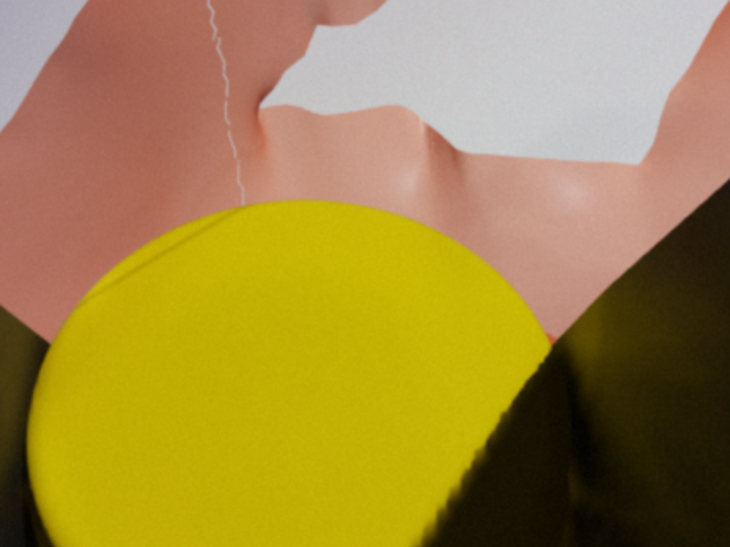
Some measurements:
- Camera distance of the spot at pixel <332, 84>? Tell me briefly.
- Roughly 0.326 metres from the viewpoint.
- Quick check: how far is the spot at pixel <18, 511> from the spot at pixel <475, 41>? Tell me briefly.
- Looks like 0.291 metres.
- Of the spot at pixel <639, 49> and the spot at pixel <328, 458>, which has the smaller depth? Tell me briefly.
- Going with the spot at pixel <328, 458>.
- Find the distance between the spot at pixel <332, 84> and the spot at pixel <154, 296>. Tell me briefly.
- Looks like 0.256 metres.
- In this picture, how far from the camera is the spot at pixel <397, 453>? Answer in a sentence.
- I'd say 0.069 metres.
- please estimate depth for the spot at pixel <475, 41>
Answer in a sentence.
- I'd estimate 0.339 metres.
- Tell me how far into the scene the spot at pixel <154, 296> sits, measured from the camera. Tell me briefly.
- About 0.078 metres.
